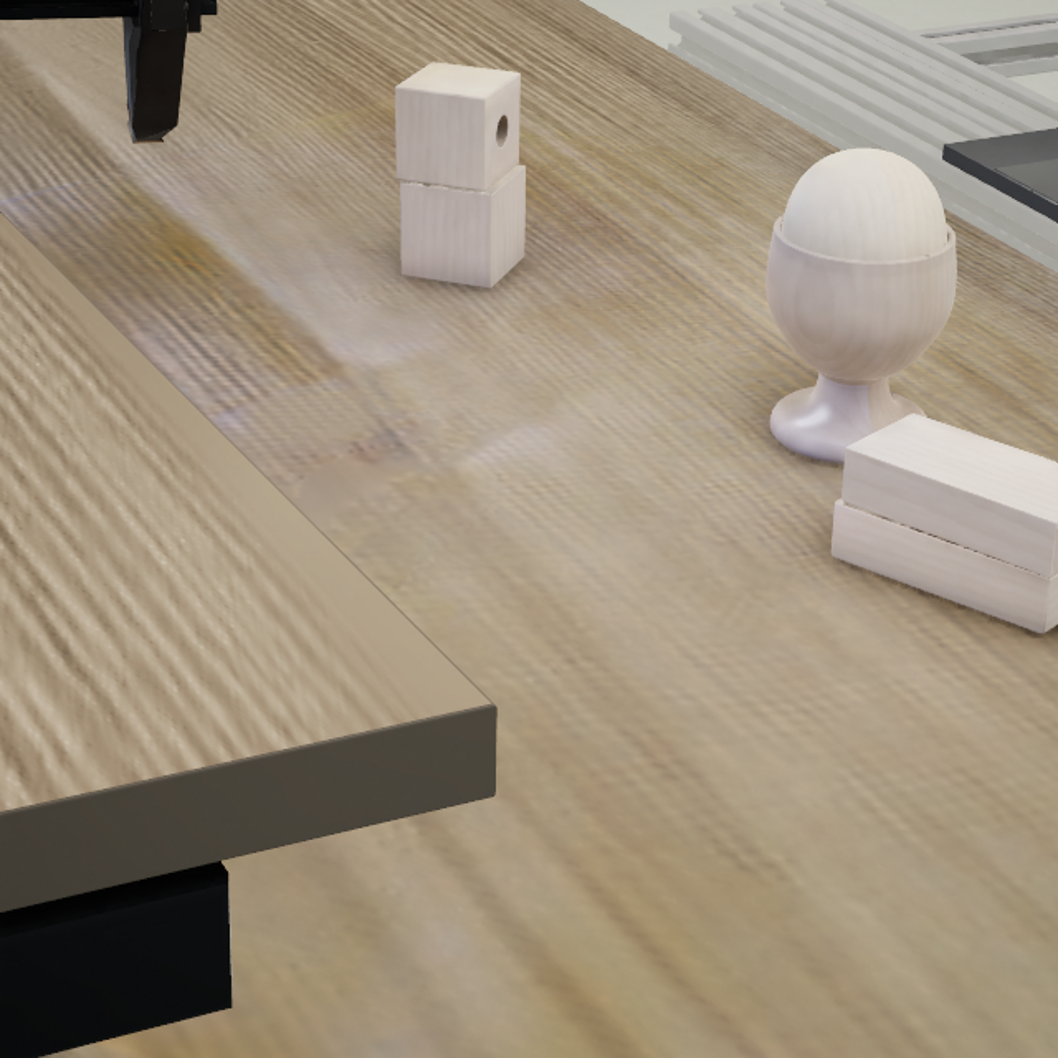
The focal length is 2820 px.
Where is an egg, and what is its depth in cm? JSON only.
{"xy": [881, 205], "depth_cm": 71.4}
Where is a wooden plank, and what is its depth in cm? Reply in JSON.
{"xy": [924, 476], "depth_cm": 66.5}
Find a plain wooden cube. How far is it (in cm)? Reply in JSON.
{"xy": [447, 225], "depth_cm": 84.6}
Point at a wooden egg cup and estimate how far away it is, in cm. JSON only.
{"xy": [901, 300], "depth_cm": 71.8}
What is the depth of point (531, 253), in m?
0.879
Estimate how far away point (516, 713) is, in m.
0.623
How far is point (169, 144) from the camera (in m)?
0.967
